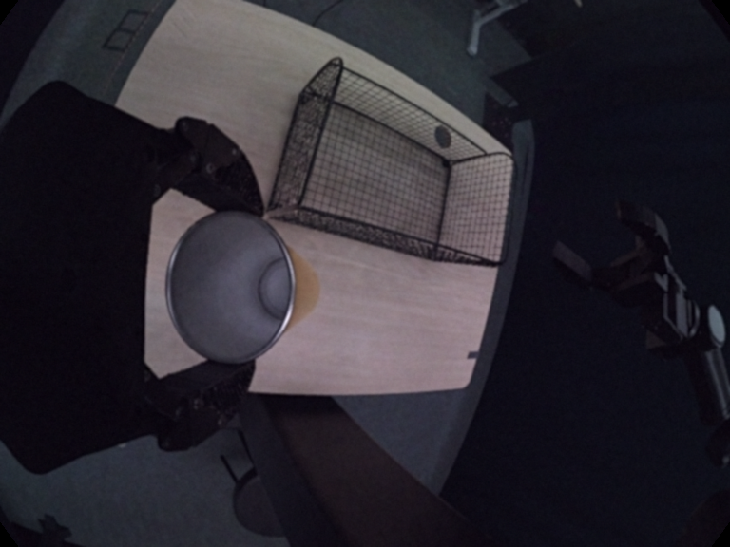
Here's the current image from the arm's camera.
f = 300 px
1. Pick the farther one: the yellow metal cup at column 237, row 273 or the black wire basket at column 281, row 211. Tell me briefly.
My answer is the black wire basket.
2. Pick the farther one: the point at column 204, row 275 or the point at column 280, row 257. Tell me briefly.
My answer is the point at column 280, row 257.
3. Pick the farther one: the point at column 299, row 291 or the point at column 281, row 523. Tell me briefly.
My answer is the point at column 281, row 523.
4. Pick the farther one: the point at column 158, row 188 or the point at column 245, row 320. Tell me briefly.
My answer is the point at column 245, row 320.
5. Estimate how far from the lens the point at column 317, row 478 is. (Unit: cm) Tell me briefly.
That's 29.6 cm.
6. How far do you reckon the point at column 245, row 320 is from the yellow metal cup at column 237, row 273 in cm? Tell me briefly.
They're about 3.8 cm apart.
